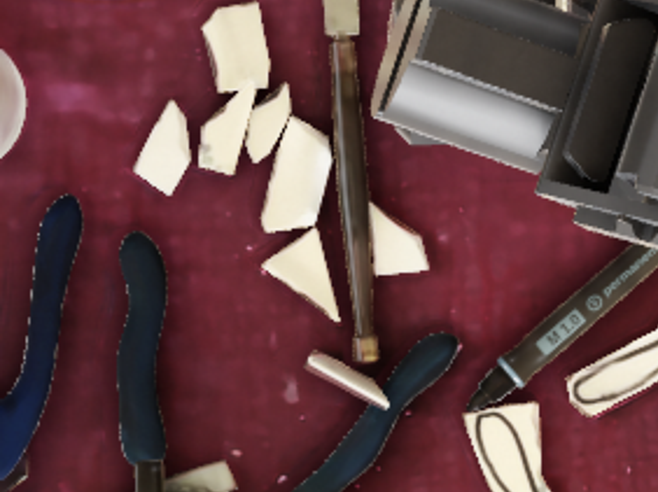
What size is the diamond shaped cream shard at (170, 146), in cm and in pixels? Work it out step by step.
Actual size ≈ 3.0 cm
Edge pixels: (151, 182), (185, 119)
Size in pixels = sqrt((185 - 151)^2 + (182 - 119)^2) = 72 px
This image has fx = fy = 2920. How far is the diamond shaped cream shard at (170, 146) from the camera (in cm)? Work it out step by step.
Depth = focal length * actual size / size in pixels = 2920 * 3.0 / 72 = 121.7 cm
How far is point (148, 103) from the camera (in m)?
1.236
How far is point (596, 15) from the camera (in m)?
0.984
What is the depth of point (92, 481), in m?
1.207
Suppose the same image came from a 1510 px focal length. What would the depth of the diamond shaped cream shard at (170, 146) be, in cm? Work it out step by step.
Depth = focal length * actual size / size in pixels = 1510 * 3.0 / 72 = 62.9 cm
